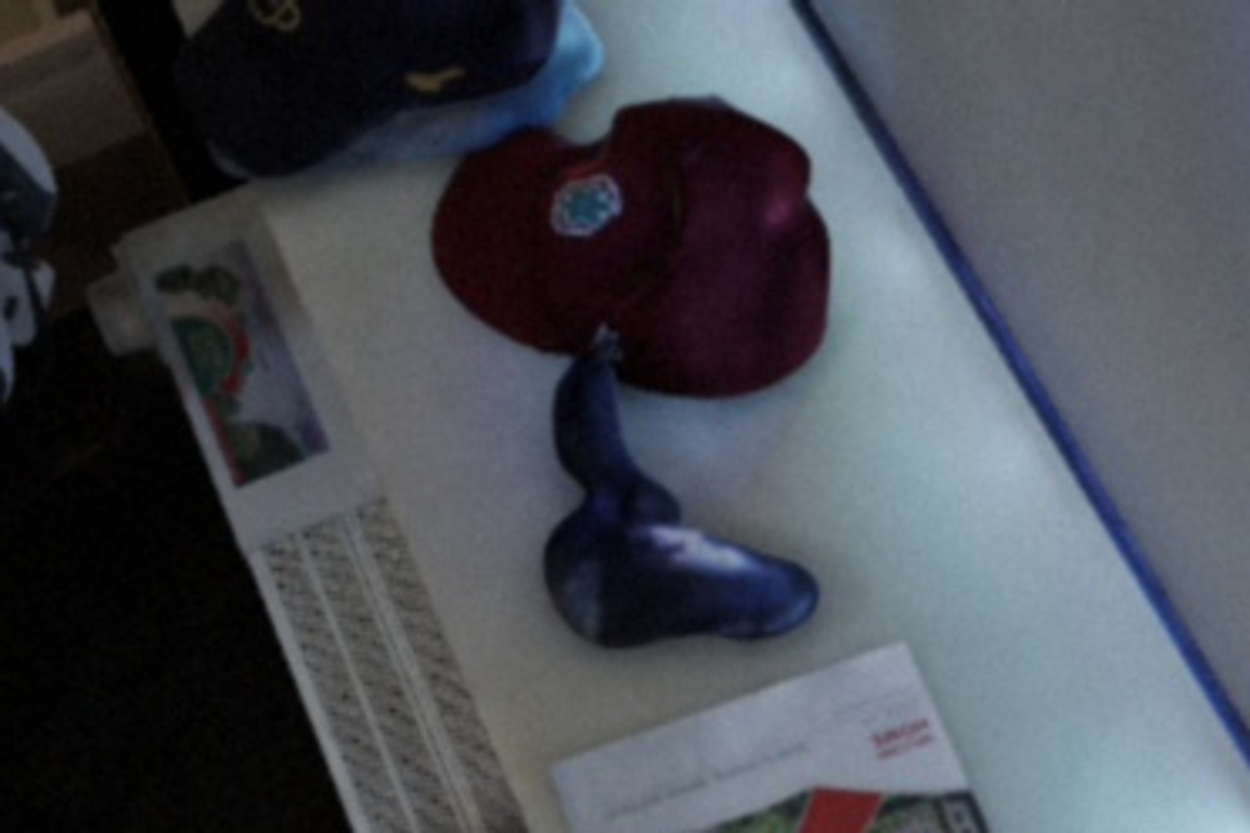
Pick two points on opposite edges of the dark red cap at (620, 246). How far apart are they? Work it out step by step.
True span ≈ 26.5 cm
Endpoints: (430, 246), (829, 246)
Span in pixels = 829 − 430 = 399 px
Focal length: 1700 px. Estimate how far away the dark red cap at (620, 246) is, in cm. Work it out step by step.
Depth = focal length × true span ÷ span in pixels = 1700 × 26.5 ÷ 399 = 112.9 cm
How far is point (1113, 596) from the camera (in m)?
1.009
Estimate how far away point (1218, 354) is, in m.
0.798
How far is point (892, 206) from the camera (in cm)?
111.3
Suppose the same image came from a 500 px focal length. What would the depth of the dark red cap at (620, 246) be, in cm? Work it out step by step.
Depth = focal length × true span ÷ span in pixels = 500 × 26.5 ÷ 399 = 33.2 cm
